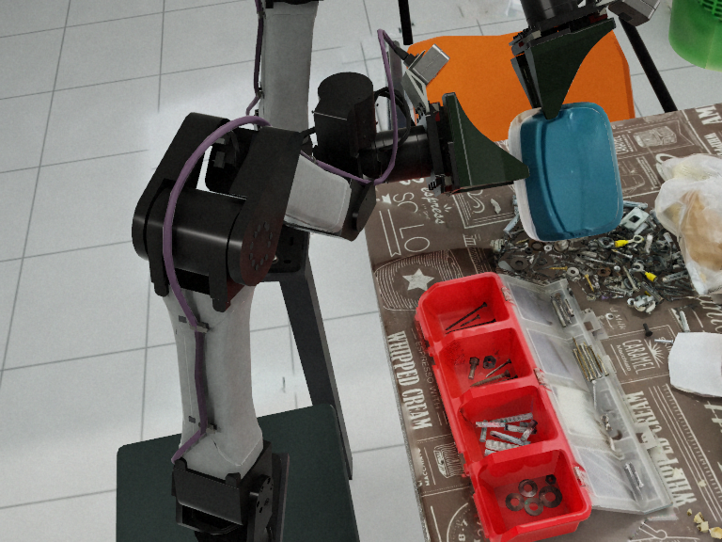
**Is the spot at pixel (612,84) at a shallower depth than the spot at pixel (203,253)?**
No

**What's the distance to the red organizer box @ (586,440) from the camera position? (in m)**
The camera sees the red organizer box @ (586,440) at a depth of 0.861 m.

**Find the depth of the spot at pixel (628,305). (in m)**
From the lens, the spot at pixel (628,305) is about 0.997 m away.

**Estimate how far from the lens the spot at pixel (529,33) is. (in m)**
The spot at pixel (529,33) has a depth from the camera of 0.881 m.

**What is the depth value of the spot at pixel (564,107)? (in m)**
The image puts the spot at pixel (564,107) at a depth of 0.922 m.

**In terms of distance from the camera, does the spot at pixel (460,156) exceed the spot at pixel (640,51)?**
No

